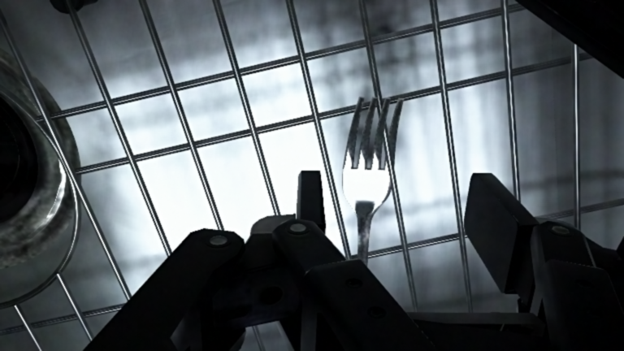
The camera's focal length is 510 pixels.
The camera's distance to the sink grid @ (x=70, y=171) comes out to 21.8 cm.
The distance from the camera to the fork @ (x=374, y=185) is 22.7 cm.
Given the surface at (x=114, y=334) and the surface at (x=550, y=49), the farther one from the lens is the surface at (x=550, y=49).
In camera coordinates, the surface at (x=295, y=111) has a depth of 24.1 cm.
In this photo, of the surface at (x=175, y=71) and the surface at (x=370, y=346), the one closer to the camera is the surface at (x=370, y=346).
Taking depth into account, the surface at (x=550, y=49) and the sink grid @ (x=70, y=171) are 22.0 cm apart.
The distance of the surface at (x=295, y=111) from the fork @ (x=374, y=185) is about 5.2 cm.
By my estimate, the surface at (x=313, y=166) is 25.2 cm from the camera.
